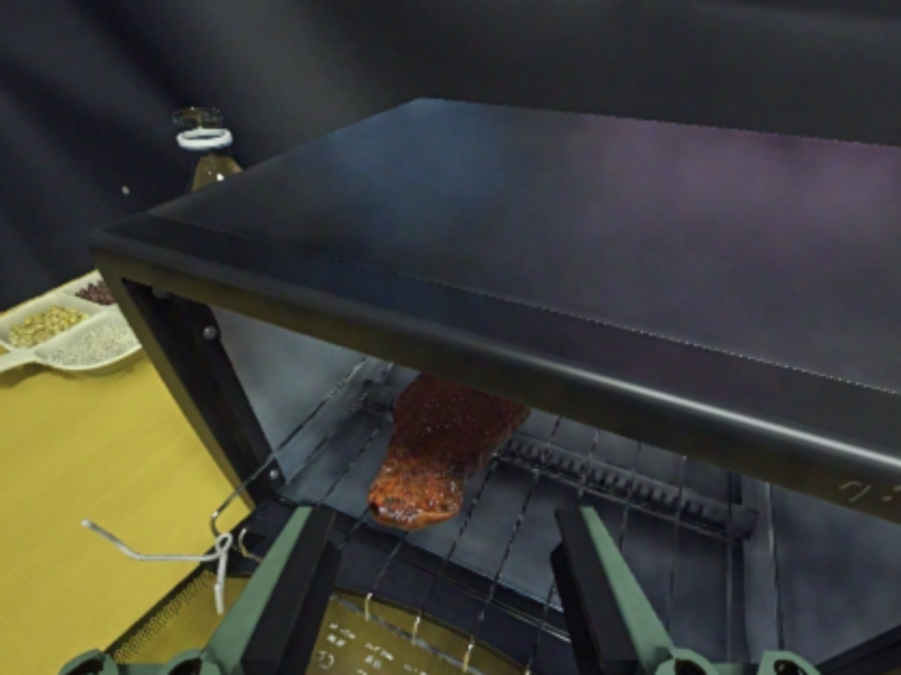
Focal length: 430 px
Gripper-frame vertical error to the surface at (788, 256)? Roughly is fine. Just 3 inches up.
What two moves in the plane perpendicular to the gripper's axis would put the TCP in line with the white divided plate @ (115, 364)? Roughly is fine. Go 11 inches to the left and 1 inch down.
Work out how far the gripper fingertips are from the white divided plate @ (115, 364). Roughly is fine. 14 inches from the fingertips.
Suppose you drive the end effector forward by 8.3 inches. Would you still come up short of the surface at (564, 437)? No
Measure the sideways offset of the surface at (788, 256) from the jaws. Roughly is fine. Roughly 4 inches to the right.
